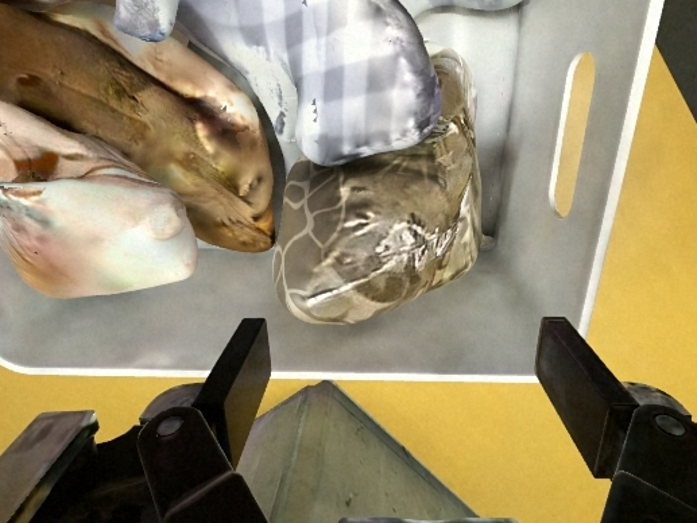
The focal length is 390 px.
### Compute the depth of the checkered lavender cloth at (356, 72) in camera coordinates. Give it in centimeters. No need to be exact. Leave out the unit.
21

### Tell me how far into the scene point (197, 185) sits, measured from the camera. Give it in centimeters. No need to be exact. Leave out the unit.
29

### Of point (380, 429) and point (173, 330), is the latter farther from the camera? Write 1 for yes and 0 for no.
0

